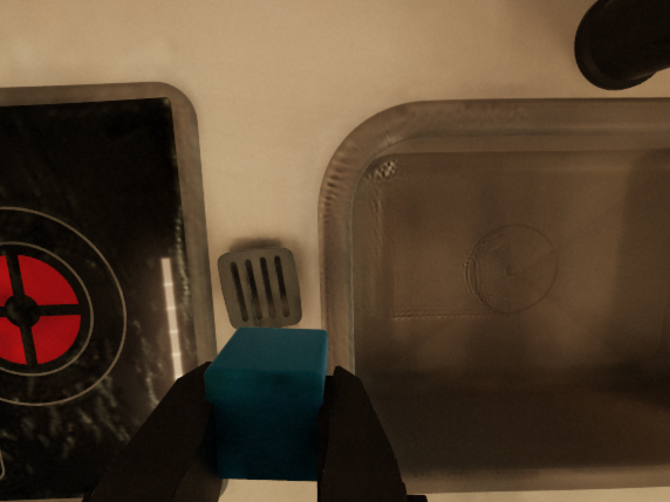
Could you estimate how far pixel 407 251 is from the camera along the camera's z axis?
0.23 metres

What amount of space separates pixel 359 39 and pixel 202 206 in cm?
9.3

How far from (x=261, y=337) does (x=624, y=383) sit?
26.1 centimetres

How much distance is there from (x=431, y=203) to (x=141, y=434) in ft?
0.63

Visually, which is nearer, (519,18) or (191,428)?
(191,428)

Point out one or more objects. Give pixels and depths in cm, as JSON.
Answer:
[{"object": "blue block", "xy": [288, 375], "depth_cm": 8.7}]

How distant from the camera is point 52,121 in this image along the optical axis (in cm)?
14.4

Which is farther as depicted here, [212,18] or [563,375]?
[563,375]

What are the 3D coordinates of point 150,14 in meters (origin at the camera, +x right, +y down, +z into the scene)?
(-0.072, -0.092, 0.143)

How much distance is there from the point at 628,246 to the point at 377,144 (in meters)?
0.19

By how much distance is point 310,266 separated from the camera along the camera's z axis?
163 millimetres

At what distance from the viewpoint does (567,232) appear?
23.4 centimetres

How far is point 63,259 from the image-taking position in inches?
6.06

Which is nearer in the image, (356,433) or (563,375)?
(356,433)

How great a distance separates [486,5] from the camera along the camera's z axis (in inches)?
5.83

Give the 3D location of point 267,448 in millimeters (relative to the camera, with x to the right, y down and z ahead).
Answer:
(-17, 49, 90)

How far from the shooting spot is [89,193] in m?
0.15

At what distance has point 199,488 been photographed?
0.257 feet
